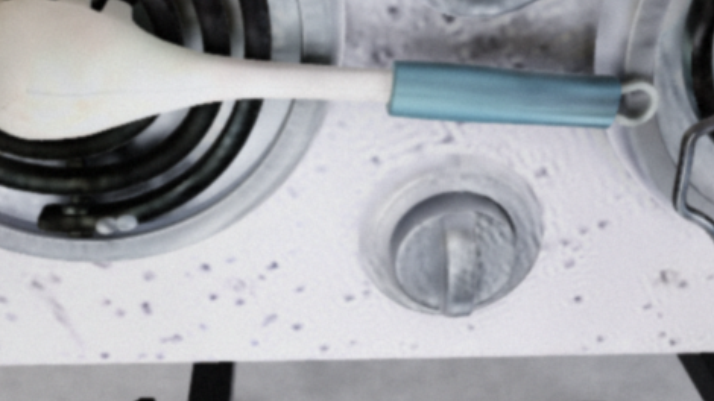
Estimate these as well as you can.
Q1. For this image, determine the depth of the white pasta spoon near column 50, row 69. Give it in cm. Digits only.
A1. 18.5

Q2. how wide would u say the stove knob near column 436, row 239 is
Give it in cm. Digits only.
A2. 3.7

Q3. What distance is there between the stove knob near column 436, row 239 and the white pasta spoon near column 50, row 69 in cm? Digits only.
A3. 11.3

Q4. Please report the distance between the lens and the stove knob near column 436, row 239. Give it in cm. Digits only.
A4. 24.5

